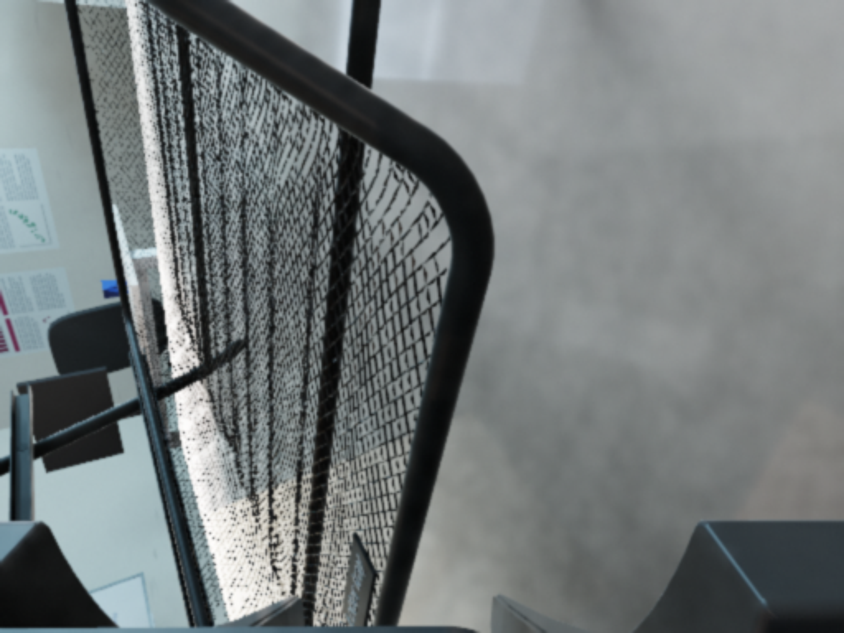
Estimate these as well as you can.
[request] As seen by the hand camera, should the hand move up or down to line up on pixel column 536, row 53? Reply in plain English.
[reply] Up, toward pixel column 536, row 53.
[request] With depth held fixed, what translation aligns the gripper with pixel column 571, row 185? I need it in centimeters. Reply in plain English.
[reply] Just 3.9cm right and 10.9cm up.
[request] Quick one: lateral offset from the jaws to pixel column 536, row 53? I need it in centimeters. Reply in plain English.
[reply] 3.2cm right, roughly.
[request] Does the ray from the fingers go within 3.6cm of pixel column 473, row 526?
[reply] yes
[request] How far must you still advance to be level with pixel column 536, row 53? I need it in centimeters. Reply in plain English.
[reply] Approximately 2.7cm.
